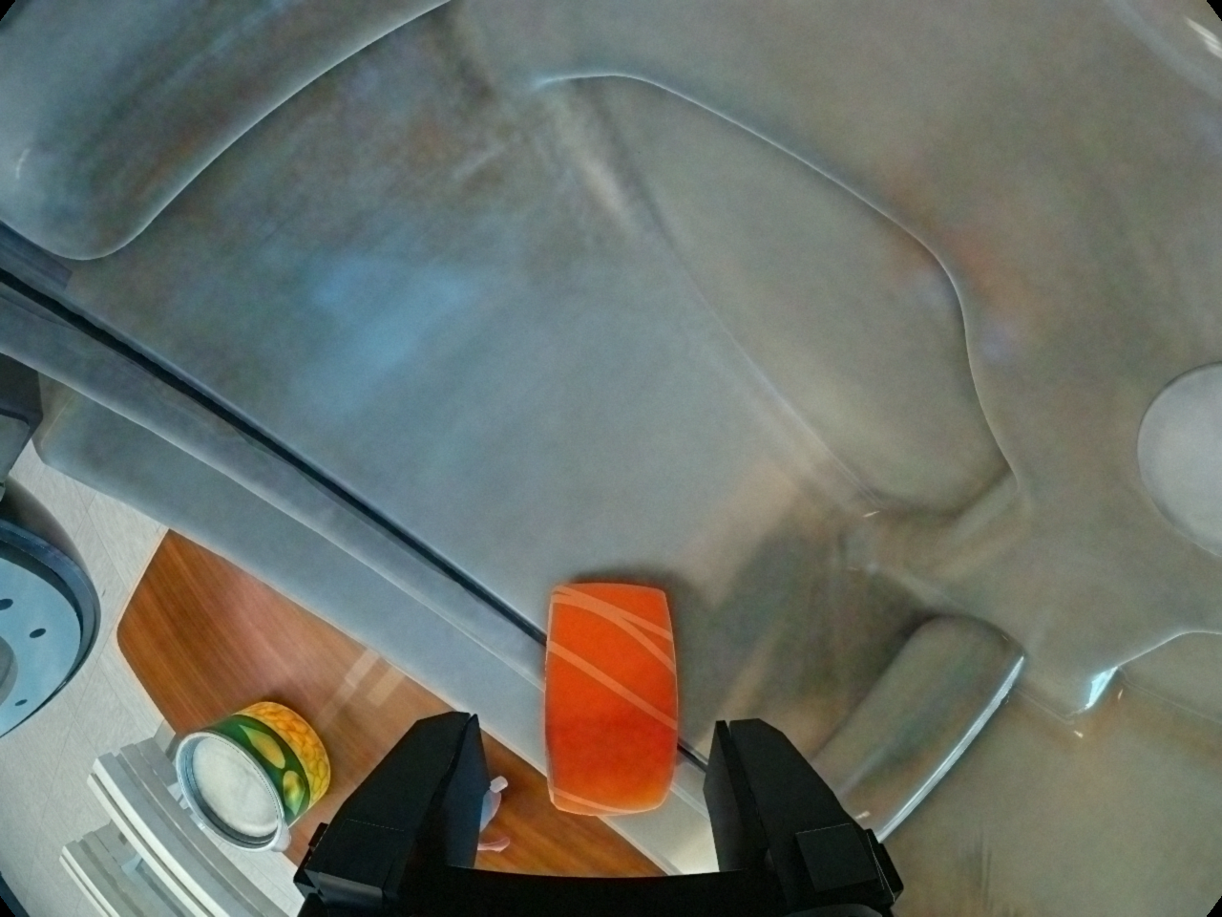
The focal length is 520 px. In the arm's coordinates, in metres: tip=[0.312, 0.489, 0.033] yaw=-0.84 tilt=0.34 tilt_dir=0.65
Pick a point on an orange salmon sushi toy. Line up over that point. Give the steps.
Orange salmon sushi toy: pixel (630, 636)
Going straight down, the gripper lands at: (595, 717)
Offset right in the image ≈ 0.008 m
Offset up in the image ≈ 0.027 m
Image right, in the arm's axes = (cos(yaw), sin(yaw)) = (cos(-0.84), sin(-0.84)) = (0.667, -0.745)
Image up, in the arm's axes = (-sin(yaw), cos(yaw)) = (0.745, 0.667)
Move = offset right × image right + offset up × image up = 0.008 × (0.667, -0.745) + 0.027 × (0.745, 0.667) = (0.025, 0.012) m
New position = tip + move = (0.312, 0.489) + (0.025, 0.012) = (0.337, 0.501) m
Distance to move = √(0.025² + 0.012²) = 0.028 m
Lined up before moving (within 0.02 m)? 0.028 ≥ 0.02, so no
